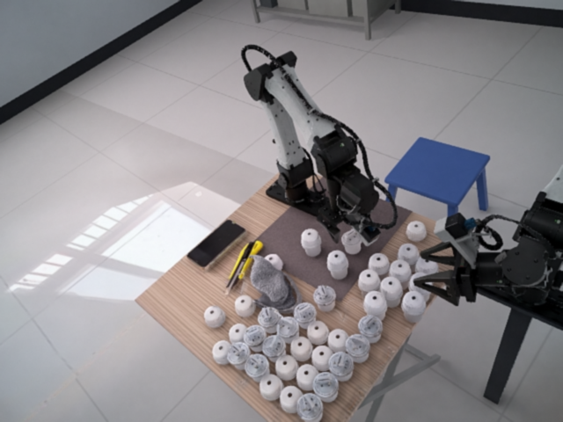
Give an estimate of the distance between the black smartphone at pixel (x=230, y=234) and the white plastic housing at pixel (x=289, y=407). (in centimeters) 50.5
For this image, determine the depth of the low stool at pixel (x=452, y=163). (in centimeters) 162.0
Which one is closer up, the white plastic housing at pixel (x=289, y=407) or the spot at (x=472, y=161)? white plastic housing at pixel (x=289, y=407)
Need the closer of the gray knitted cloth at pixel (x=279, y=288) and the black smartphone at pixel (x=230, y=234) to the camera. gray knitted cloth
Tell me how far it is between the gray knitted cloth at pixel (x=279, y=288) and the low stool at pixel (x=452, y=163). (in centimeters) 92.5
What is the distance between the camera and the spot at (x=338, y=126) in centimeters? 91.4
